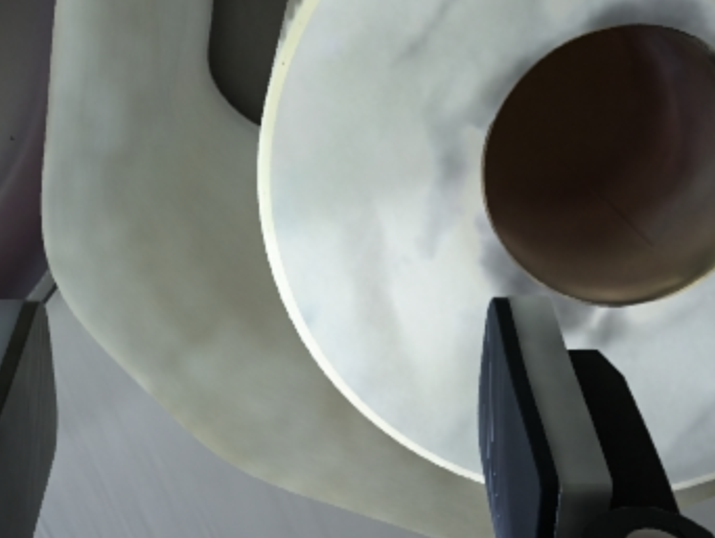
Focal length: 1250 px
How far does pixel 486,239 sit from pixel 235,141?
a) 334 millimetres
b) 238 millimetres
c) 470 millimetres
Answer: b) 238 millimetres
how far is it pixel 488,183 to pixel 617,220
a) 31 millimetres
b) 44 millimetres
Answer: b) 44 millimetres
how far is pixel 216,145 from pixel 300,220 in real life
a) 208 millimetres
b) 106 millimetres
c) 55 millimetres
d) 406 millimetres
Answer: a) 208 millimetres
Can you tell how far pixel 235,141 is from the camera?
a) 237 millimetres
b) 417 millimetres
Answer: b) 417 millimetres
